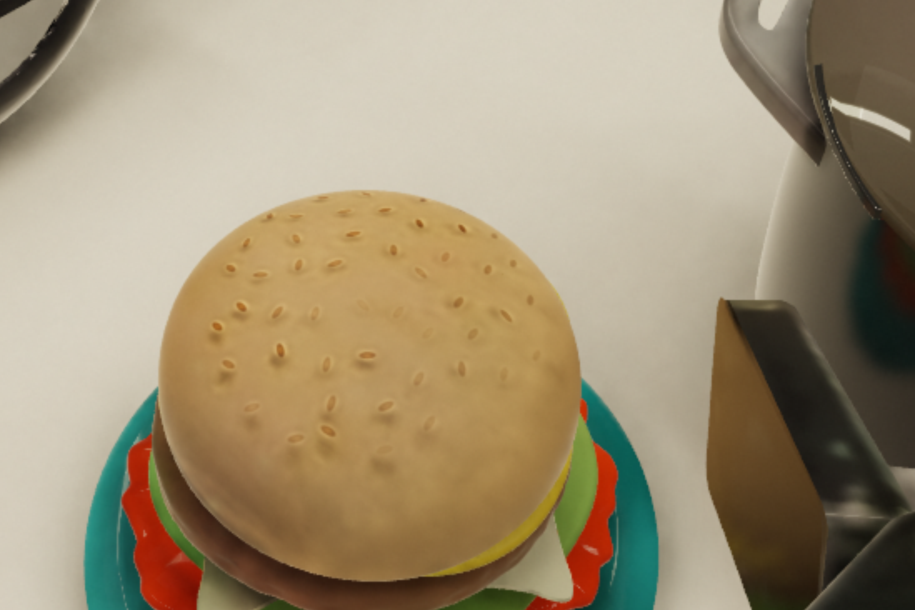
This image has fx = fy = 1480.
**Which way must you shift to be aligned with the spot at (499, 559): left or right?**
right

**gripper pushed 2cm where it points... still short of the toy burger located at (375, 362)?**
yes

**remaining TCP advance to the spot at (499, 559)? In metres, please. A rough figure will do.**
approx. 0.04m

